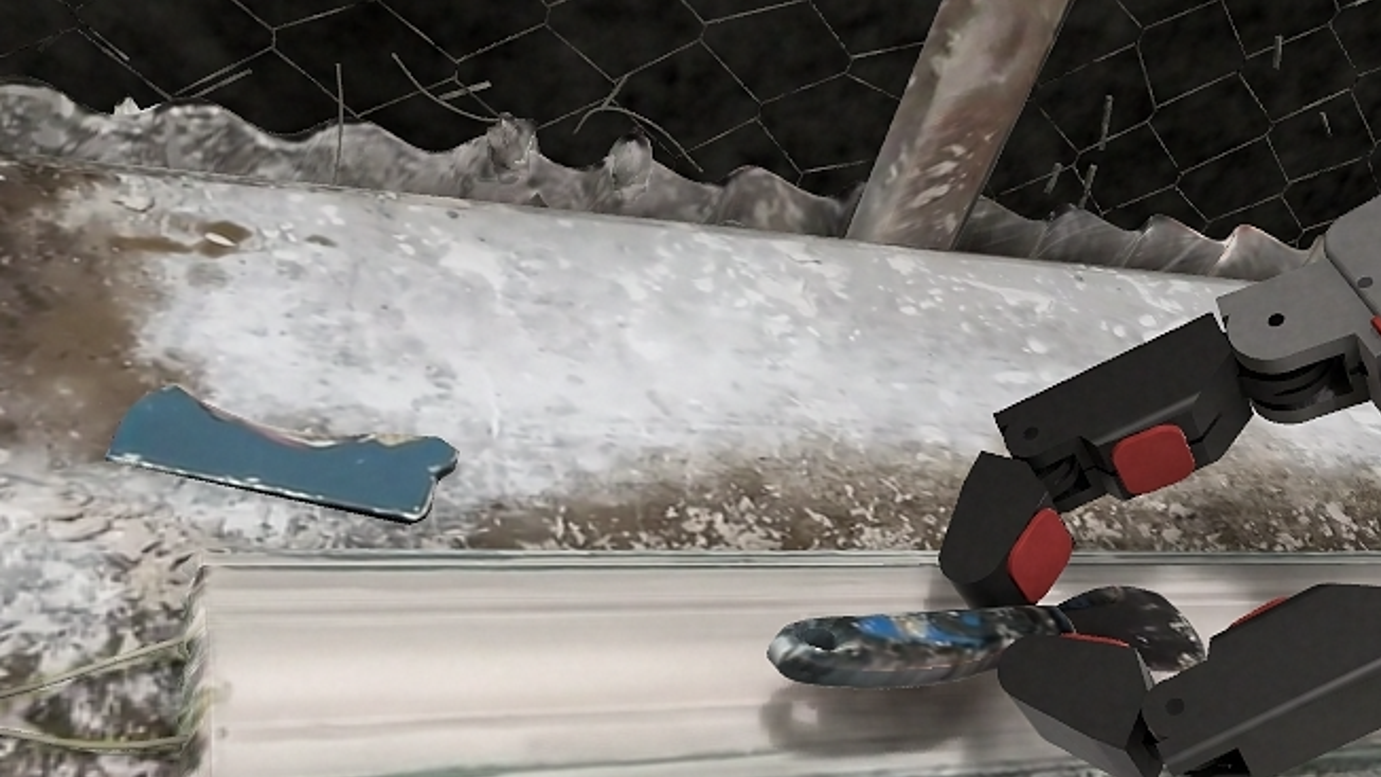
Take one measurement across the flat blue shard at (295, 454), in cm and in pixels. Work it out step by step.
Real span: about 12.0 cm
Edges: (121, 420), (437, 483)
Span in the image = sqrt((437 - 121)^2 + (483 - 420)^2) = 322 px
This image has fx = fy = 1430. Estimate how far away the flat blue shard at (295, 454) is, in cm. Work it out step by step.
Distance = focal length * real span / span in the image = 1430 * 12.0 / 322 = 53.3 cm
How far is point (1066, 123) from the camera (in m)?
2.295
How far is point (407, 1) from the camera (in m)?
1.832
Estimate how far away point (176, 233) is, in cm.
63.1
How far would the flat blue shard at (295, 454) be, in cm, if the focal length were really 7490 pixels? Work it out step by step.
Distance = focal length * real span / span in the image = 7490 * 12.0 / 322 = 279.1 cm
